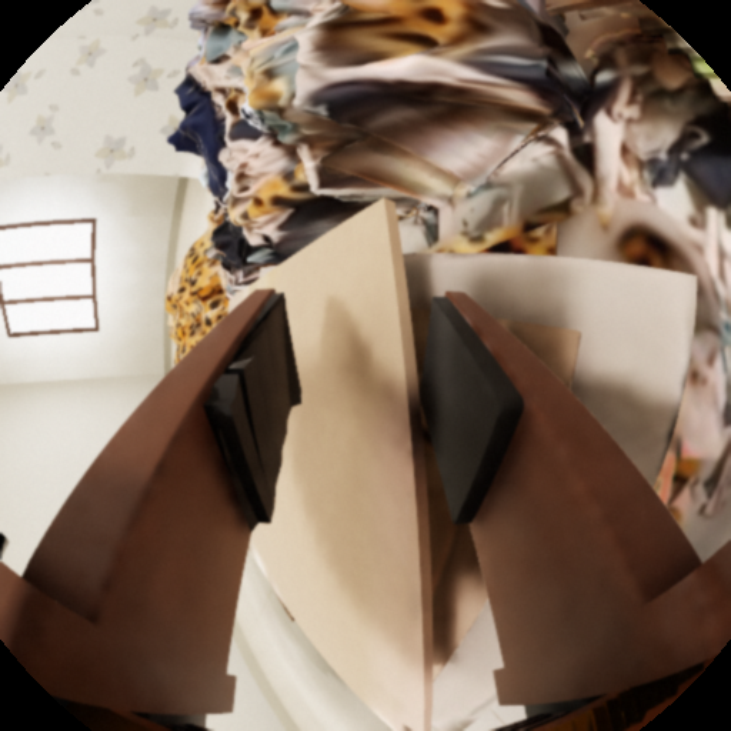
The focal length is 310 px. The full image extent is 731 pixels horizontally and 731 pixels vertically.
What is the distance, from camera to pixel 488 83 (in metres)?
0.079

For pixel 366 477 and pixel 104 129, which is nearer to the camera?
pixel 366 477

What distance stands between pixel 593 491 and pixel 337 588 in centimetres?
9.7

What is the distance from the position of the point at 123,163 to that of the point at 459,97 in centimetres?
103.4

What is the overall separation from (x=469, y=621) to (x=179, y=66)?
1179mm

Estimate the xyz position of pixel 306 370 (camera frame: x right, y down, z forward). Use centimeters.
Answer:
(-1.9, 0.2, 10.0)

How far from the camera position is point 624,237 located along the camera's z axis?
9.6 centimetres

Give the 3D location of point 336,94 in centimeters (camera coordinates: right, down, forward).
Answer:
(-1.2, -10.9, 9.3)

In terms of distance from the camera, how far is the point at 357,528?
0.249 ft

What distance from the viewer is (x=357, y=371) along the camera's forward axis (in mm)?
75

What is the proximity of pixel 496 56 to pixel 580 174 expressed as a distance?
2.71 inches

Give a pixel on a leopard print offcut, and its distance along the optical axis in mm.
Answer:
[174,309], 487 mm

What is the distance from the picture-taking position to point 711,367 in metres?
0.070

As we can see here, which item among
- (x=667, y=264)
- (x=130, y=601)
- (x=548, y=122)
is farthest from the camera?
(x=548, y=122)

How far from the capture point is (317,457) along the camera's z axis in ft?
0.310

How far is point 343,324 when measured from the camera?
0.081m

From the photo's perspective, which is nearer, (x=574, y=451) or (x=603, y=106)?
(x=574, y=451)

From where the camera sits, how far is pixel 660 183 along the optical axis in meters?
0.076
